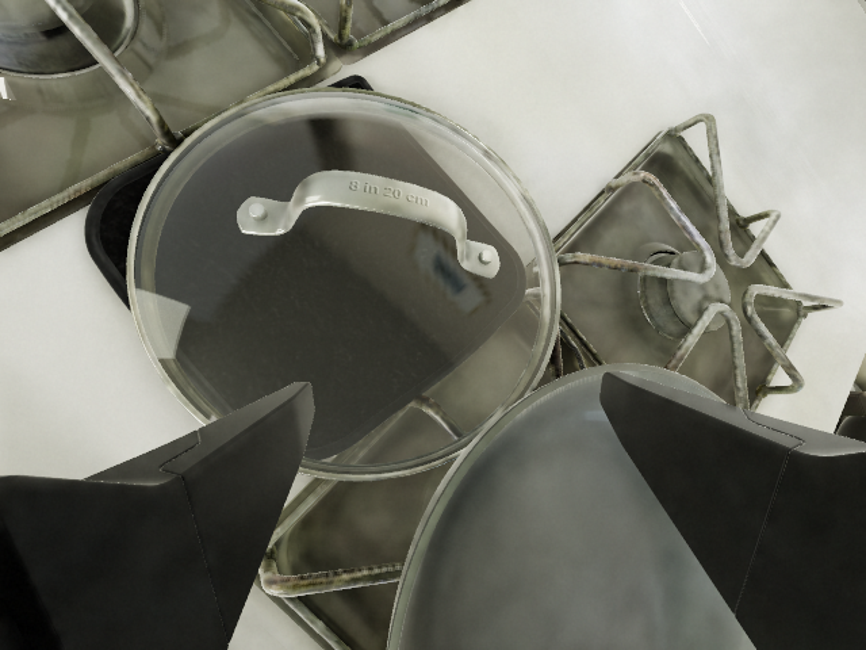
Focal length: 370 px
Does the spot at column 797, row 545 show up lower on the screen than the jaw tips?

Yes

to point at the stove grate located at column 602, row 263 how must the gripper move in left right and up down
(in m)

Right 0.102m / up 0.019m

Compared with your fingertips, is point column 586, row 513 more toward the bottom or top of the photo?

Bottom

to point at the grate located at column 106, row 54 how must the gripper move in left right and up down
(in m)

Left 0.139m / up 0.112m

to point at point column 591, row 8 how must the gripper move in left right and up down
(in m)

Right 0.140m / up 0.212m

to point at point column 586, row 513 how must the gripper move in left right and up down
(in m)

Right 0.074m / down 0.099m

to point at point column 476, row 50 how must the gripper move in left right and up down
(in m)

Right 0.033m / up 0.159m

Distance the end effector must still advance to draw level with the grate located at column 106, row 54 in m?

~0.088m

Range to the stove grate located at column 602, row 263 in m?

~0.228m

